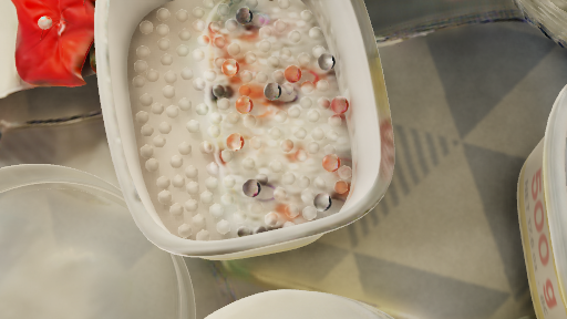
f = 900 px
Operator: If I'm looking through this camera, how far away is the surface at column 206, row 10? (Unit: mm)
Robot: roughly 400 mm
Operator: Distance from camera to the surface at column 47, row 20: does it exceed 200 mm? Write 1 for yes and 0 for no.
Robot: 1
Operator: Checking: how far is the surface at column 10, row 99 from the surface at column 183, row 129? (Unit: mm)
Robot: roughly 120 mm
